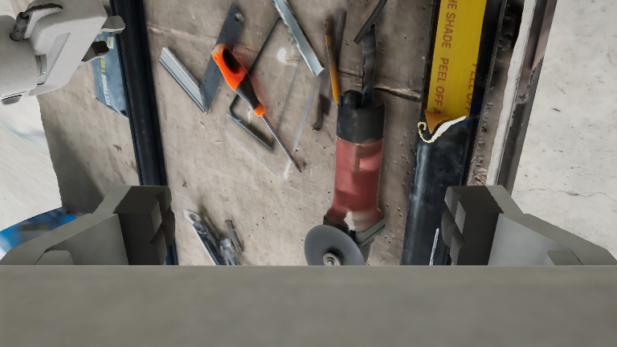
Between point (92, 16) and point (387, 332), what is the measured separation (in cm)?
56.6

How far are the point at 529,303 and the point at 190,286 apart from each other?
0.056 metres

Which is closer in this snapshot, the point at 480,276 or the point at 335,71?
the point at 480,276

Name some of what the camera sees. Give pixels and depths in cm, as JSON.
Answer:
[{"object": "yellow pencil", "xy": [333, 79], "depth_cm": 59.7}, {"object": "red angle grinder", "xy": [353, 161], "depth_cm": 56.3}, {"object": "silver metal strip", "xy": [294, 31], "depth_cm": 61.7}, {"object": "large steel square", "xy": [214, 78], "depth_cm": 75.1}, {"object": "orange handled screwdriver", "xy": [234, 80], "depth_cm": 68.3}]

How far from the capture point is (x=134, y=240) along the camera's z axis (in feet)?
0.405

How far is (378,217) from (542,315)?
54.3 cm

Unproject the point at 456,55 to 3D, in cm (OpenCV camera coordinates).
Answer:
(14.2, -11.3, 46.1)

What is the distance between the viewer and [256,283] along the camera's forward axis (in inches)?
3.22

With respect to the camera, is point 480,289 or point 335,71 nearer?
point 480,289

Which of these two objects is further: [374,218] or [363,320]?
[374,218]

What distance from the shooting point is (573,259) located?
0.100 metres

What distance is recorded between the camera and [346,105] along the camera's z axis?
541 millimetres

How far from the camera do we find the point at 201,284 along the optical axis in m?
0.081

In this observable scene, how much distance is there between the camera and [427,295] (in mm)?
79

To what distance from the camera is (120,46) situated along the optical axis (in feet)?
2.804

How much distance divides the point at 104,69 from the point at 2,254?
669 millimetres

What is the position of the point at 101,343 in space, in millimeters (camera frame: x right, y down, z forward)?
(-30, 25, 71)

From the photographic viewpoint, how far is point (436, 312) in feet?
0.250
